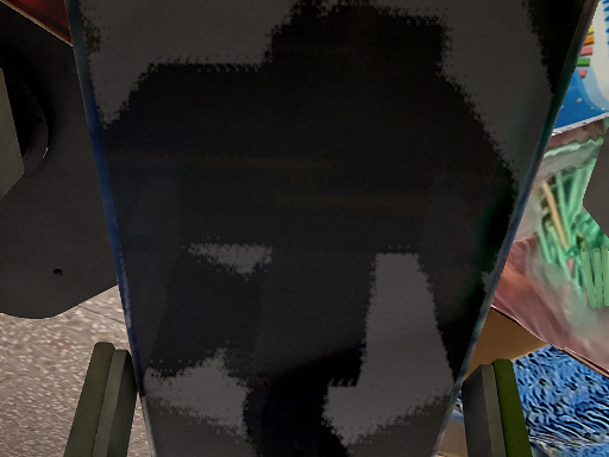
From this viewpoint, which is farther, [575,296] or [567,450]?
[567,450]

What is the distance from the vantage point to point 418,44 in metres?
0.075

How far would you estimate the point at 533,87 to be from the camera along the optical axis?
0.079 metres

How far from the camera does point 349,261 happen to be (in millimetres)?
105

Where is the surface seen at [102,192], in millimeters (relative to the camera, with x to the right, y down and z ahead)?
(-33, -6, 95)

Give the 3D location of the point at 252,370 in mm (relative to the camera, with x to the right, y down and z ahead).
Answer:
(-12, 32, 133)

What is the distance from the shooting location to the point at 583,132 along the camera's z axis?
0.317 metres

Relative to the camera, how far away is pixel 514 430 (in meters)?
0.128

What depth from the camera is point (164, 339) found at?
0.124 metres

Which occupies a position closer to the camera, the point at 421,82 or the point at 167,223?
the point at 421,82

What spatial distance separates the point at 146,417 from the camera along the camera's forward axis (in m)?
0.150

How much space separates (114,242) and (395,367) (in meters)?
0.067

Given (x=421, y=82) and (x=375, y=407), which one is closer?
(x=421, y=82)

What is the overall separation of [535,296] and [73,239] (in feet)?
1.766

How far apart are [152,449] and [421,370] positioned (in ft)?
0.268

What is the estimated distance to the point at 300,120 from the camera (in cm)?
8.4

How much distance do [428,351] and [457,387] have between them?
0.018 metres
